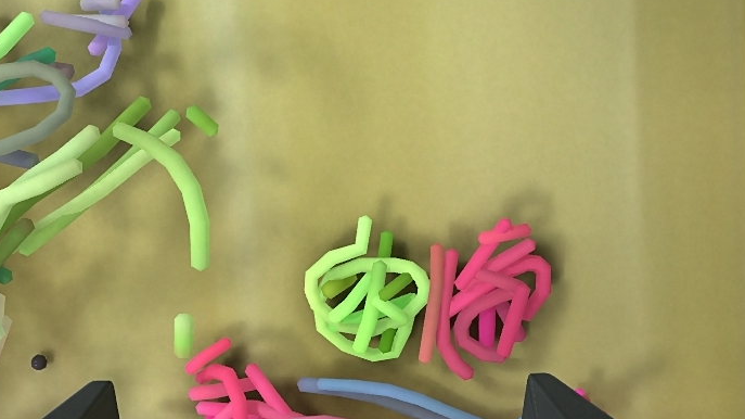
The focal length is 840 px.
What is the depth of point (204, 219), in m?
0.224
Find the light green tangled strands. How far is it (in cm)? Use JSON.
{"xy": [379, 266], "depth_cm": 27.2}
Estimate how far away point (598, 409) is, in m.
0.100
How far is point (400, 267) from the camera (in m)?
0.275
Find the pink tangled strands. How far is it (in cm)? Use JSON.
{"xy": [493, 293], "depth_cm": 27.7}
